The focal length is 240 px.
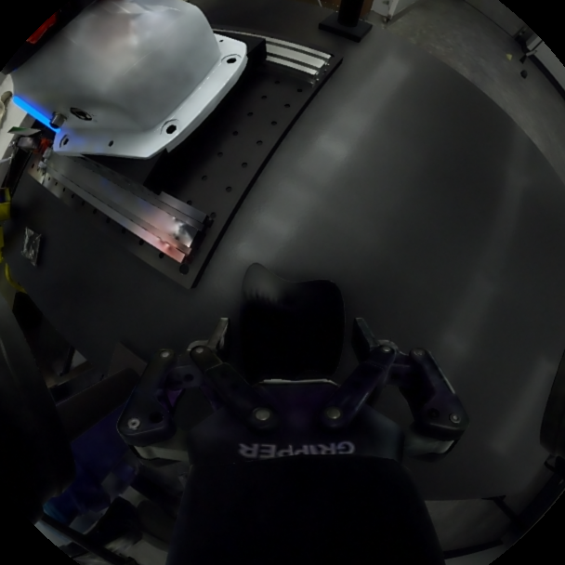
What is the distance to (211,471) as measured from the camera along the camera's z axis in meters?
0.045

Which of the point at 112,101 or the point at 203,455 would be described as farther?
the point at 112,101

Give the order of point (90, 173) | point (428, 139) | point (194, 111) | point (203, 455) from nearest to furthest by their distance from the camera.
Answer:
point (203, 455)
point (194, 111)
point (90, 173)
point (428, 139)

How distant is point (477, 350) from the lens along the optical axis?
198 mm

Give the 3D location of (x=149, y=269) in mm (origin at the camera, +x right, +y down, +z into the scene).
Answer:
(-123, -11, 200)

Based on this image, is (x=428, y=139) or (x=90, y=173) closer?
(x=90, y=173)

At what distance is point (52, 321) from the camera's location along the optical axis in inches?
7.99

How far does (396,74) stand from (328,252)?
24.6 centimetres

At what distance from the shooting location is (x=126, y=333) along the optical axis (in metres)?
0.201

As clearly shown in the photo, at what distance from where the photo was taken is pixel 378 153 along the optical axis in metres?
0.195

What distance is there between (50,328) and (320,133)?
1.334 meters

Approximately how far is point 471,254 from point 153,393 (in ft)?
0.931

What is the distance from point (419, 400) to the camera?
9.6 cm

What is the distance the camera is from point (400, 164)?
0.641 feet

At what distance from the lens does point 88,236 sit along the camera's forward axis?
0.200 m

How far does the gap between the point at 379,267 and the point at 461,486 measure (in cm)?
37.8

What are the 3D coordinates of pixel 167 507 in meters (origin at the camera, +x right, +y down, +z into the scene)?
(-0.744, 1.461, 0.954)
